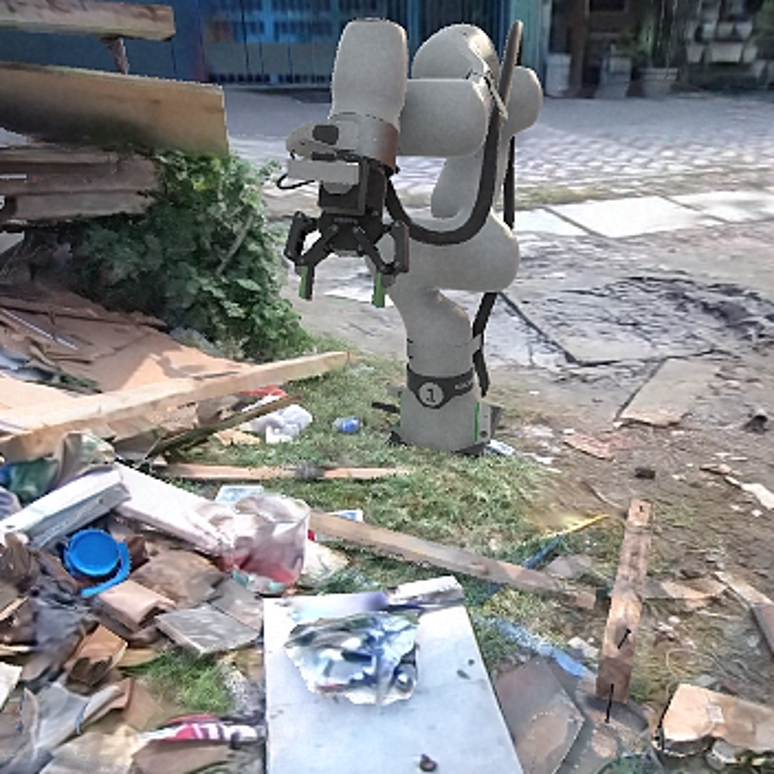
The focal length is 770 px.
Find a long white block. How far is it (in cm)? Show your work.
Pixel: (45, 506)
Edge pixels: (0, 540), (118, 469)
Size in pixels = √((118 − 0)² + (540 − 469)²) = 138 px
Actual size ≈ 16.7 cm
Distance from the camera = focal length × actual size ÷ size in pixels = 770 × 16.7 ÷ 138 = 93.2 cm
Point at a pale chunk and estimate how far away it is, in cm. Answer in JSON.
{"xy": [764, 728], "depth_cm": 83.2}
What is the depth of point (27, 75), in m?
1.223
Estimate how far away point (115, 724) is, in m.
0.745
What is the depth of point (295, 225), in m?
0.947
